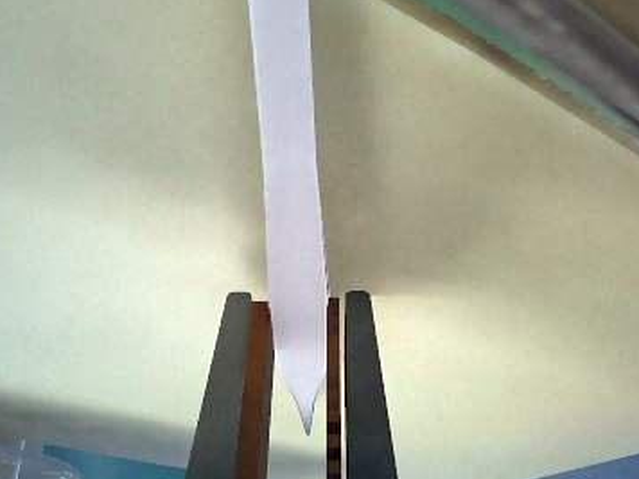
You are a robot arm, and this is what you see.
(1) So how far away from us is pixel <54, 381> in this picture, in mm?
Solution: 174 millimetres or so.
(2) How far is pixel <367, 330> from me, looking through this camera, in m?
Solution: Pixel <367, 330> sits about 0.116 metres away.
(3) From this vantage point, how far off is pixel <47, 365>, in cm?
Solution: About 16.6 centimetres.
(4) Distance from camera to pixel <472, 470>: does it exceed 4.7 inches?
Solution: yes
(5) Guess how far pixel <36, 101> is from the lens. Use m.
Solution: Estimated at 0.094 metres.
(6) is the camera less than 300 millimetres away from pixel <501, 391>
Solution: yes
